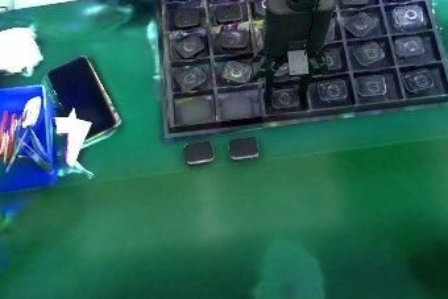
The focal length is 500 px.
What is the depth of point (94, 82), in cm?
87.8
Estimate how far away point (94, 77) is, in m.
0.881
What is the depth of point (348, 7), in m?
0.888
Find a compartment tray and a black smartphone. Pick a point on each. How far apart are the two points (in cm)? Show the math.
Compartment tray: pixel (231, 113), depth ≈ 84.5 cm
Black smartphone: pixel (94, 109), depth ≈ 86.0 cm
Offset in the image plane ≈ 23.6 cm
Depth offset = 86.0 − 84.5 = 1.5 cm
Distance = √(offset in the image plane² + depth offset²) = √(23.6² + 1.5²) = 23.6 cm
